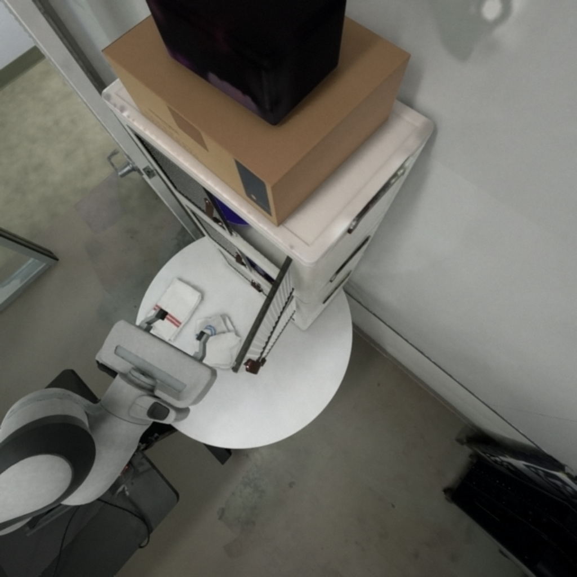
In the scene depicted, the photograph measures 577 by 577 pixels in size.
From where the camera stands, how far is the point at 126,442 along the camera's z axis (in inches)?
17.09

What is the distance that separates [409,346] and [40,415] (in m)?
1.40

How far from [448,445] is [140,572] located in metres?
1.91

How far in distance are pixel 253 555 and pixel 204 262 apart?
1.66 meters

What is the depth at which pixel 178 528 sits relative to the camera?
1643 millimetres

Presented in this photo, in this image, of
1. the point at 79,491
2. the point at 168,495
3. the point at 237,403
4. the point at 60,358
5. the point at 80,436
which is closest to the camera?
the point at 80,436

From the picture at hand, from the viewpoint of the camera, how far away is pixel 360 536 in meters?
1.61

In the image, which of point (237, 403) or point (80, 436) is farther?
point (237, 403)

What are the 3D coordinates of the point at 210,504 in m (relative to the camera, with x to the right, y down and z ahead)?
(-0.458, 1.267, 1.669)

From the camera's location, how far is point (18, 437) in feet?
1.01

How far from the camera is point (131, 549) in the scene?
887mm

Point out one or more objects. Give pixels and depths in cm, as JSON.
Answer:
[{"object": "cabinet tier", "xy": [287, 283], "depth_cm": 50.8}, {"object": "room door", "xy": [136, 161], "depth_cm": 102.2}]

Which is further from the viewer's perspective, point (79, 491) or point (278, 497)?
point (278, 497)

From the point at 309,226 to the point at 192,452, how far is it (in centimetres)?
183.7

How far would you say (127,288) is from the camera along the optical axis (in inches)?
79.91

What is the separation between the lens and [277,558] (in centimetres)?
159.2

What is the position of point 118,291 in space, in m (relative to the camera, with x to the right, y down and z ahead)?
(-1.210, 0.018, 2.027)

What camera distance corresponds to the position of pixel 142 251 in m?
2.10
